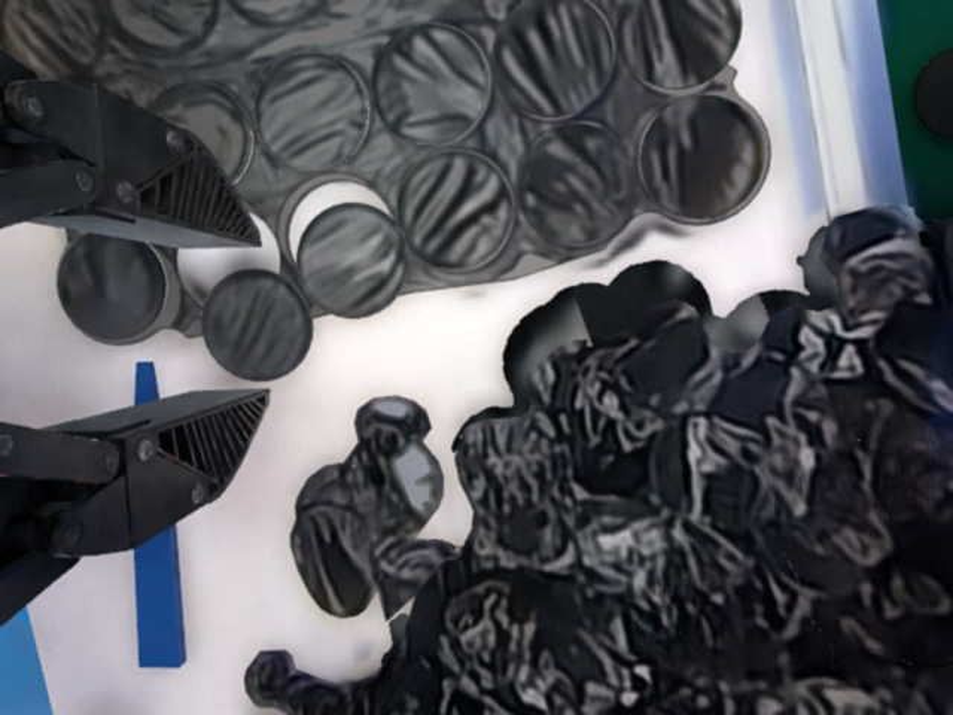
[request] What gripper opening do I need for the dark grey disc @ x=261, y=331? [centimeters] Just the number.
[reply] 3.9
